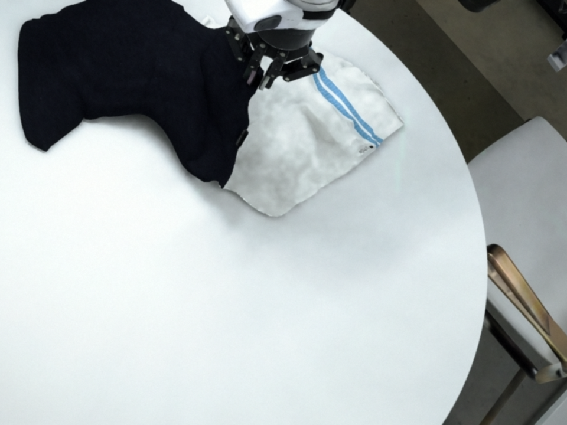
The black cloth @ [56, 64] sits 1.165 metres from the camera.
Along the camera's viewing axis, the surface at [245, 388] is 1.083 metres out.
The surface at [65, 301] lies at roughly 1.064 metres from the camera.
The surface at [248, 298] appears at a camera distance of 1.135 metres.
